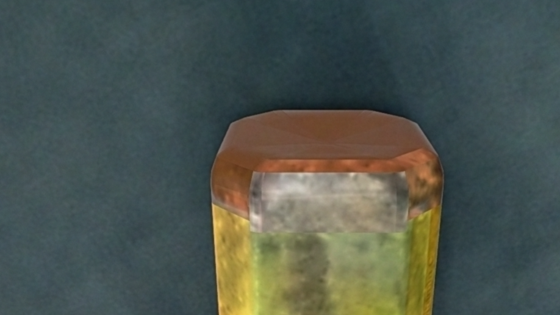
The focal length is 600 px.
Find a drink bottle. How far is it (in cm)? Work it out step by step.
Location: (305, 282)
Edge pixels: (219, 313), (431, 313)
Span in pixels = 431 − 219 = 212 px
Physical span ≈ 5.9 cm
Depth = focal length × physical span ÷ span in pixels = 600 × 5.9 ÷ 212 = 16.7 cm
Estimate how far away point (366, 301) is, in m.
0.156
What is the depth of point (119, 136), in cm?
20.4
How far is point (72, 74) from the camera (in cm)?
19.6
